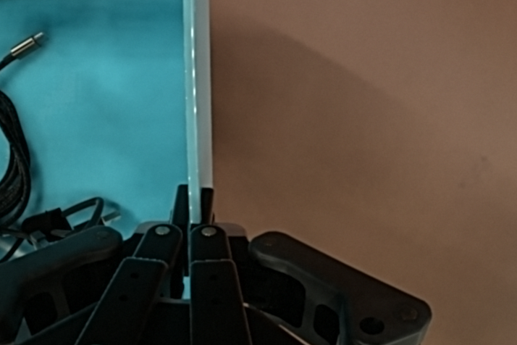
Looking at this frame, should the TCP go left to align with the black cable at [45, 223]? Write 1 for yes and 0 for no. 1
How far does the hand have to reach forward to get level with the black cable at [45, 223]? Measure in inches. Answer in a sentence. In the gripper's forward direction, the gap from the tips to the black cable at [45, 223] measures 2.5 in.
